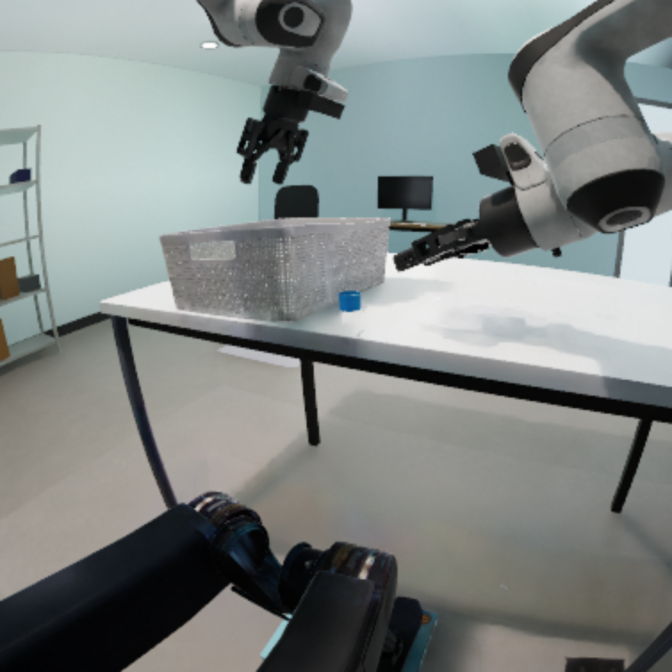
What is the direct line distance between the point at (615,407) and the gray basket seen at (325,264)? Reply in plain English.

Close to 432 millimeters.

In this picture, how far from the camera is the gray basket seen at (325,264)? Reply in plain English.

585 millimeters from the camera.

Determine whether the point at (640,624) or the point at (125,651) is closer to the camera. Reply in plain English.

The closer one is the point at (125,651).

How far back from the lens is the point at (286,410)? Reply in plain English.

About 1875 millimeters from the camera.

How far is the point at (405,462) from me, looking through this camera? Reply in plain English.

The camera is 1438 millimeters from the point at (405,462).

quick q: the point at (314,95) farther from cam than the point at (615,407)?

Yes.

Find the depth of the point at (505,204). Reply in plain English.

372 millimeters, roughly.

